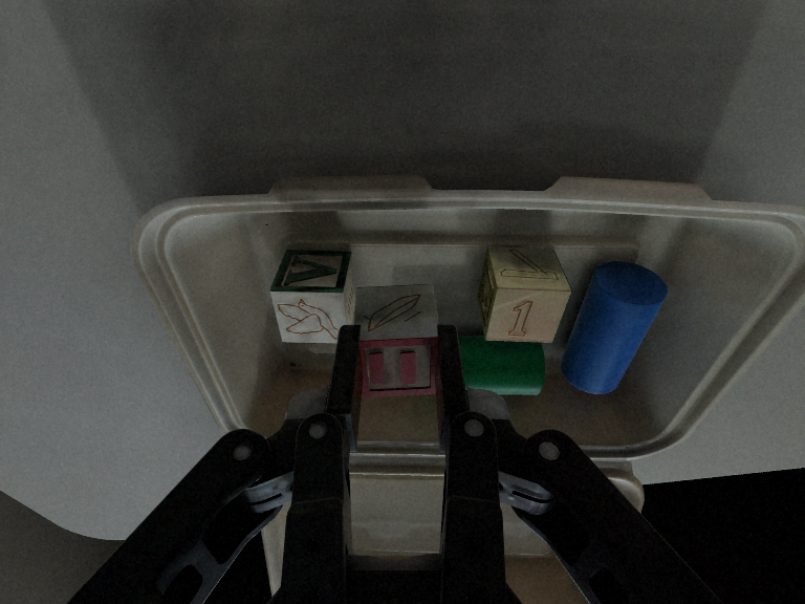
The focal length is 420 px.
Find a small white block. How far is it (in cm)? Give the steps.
Location: (325, 287)
Opposite edges: (311, 342), (313, 250)
Apparent span = sqrt((313 - 311)**2 + (342 - 250)**2) = 92 px
True span ~ 4.1 cm
Distance = focal length * true span / apparent span = 420 * 4.1 / 92 = 18.7 cm
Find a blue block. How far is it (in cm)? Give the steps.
Location: (599, 324)
Opposite edges: (574, 386), (640, 265)
Apparent span = sqrt((640 - 574)**2 + (386 - 265)**2) = 138 px
True span ~ 6.6 cm
Distance = focal length * true span / apparent span = 420 * 6.6 / 138 = 20.1 cm
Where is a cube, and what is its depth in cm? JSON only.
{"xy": [399, 338], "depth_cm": 14.1}
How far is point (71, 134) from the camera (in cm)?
17.1
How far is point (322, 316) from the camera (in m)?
0.178
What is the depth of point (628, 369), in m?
0.234
